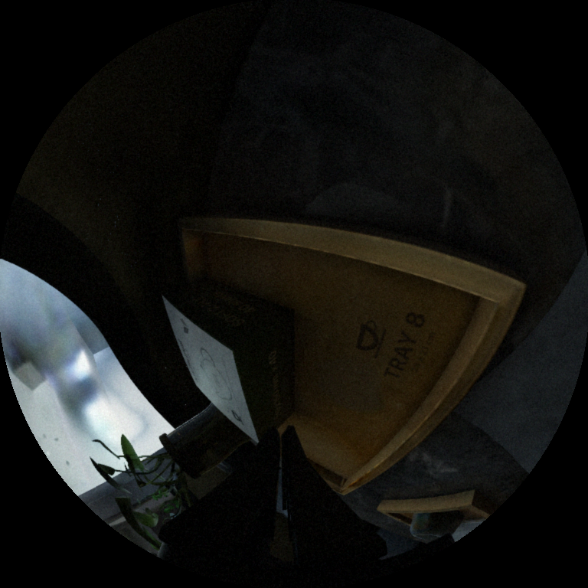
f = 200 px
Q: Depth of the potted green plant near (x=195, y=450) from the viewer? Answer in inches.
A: 5.7 inches
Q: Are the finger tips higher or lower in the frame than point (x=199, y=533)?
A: higher
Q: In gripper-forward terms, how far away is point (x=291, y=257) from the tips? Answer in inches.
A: 1.4 inches
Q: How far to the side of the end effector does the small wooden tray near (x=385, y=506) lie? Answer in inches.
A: right by 4.8 inches
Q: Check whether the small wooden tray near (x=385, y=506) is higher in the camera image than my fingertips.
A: no
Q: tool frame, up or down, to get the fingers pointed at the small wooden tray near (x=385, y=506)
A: down
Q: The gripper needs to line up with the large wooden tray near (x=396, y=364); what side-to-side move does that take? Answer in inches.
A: right by 2.3 inches
